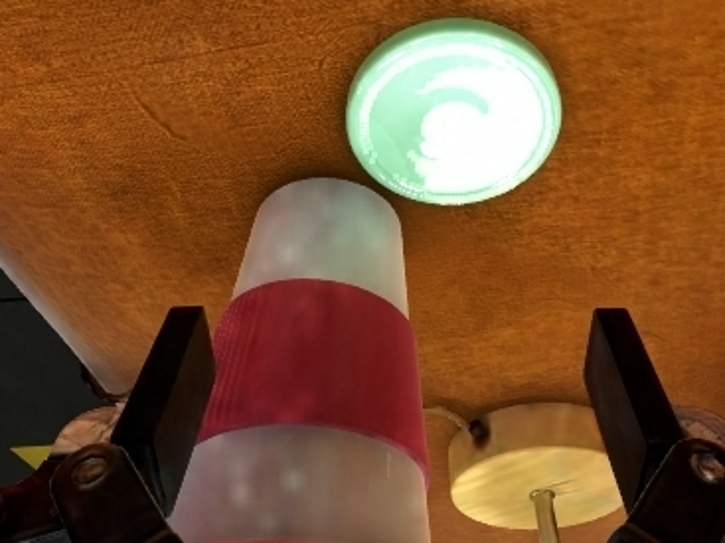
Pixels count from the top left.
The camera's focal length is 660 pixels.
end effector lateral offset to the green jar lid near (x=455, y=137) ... right 2.2 cm
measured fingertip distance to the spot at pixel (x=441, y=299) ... 19.2 cm
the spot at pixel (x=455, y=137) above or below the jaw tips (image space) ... above
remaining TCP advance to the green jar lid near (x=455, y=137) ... 11.2 cm
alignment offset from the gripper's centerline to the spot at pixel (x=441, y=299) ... right 2.1 cm; down 11.9 cm
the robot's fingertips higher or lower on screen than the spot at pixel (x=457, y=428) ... higher
